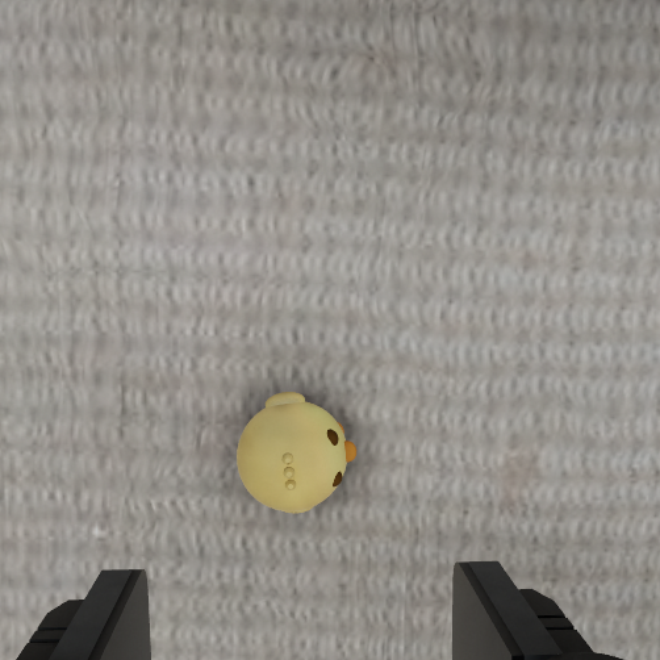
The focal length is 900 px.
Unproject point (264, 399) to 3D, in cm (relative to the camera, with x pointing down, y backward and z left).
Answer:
(2.2, -28.7, 2.1)

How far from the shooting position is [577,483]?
0.296m

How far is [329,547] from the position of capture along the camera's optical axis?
0.966 feet

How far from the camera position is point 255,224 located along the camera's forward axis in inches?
11.07

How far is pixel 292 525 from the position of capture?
11.53 inches

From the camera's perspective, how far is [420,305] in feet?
0.940

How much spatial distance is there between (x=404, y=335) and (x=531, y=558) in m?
0.087

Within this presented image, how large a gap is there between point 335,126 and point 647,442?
143mm

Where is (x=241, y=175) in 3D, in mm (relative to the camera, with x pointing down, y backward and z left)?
(-47, -279, 27)

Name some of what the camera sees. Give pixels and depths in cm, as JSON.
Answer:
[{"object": "small yellow toy", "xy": [295, 441], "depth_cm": 25.6}]

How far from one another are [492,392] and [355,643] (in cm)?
9.7

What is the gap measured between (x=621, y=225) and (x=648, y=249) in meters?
0.012

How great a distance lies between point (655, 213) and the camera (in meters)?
0.286

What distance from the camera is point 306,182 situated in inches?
11.04

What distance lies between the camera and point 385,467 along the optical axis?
0.958ft
